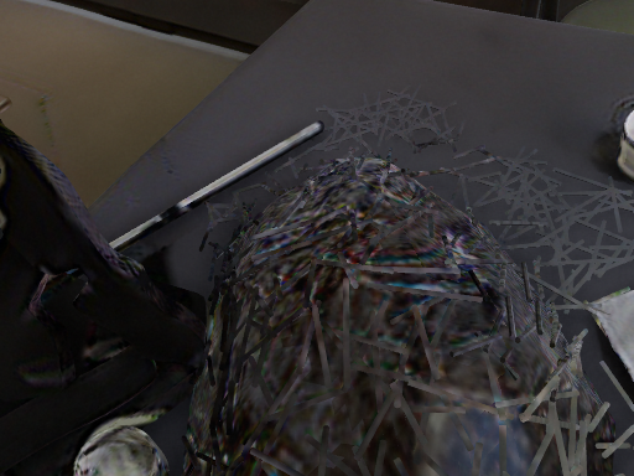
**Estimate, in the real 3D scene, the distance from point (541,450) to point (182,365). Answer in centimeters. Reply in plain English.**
Close to 12.7 centimeters.

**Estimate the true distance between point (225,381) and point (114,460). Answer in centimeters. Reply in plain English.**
About 5.2 centimeters, straight-line.

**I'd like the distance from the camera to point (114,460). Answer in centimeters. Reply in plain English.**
Roughly 22.6 centimeters from the viewpoint.

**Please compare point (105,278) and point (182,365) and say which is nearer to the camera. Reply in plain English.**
Point (105,278) is nearer the lens.

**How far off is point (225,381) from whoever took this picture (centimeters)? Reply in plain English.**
Close to 21.3 centimeters.

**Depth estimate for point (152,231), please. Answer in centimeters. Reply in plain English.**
Approximately 30.1 centimeters.

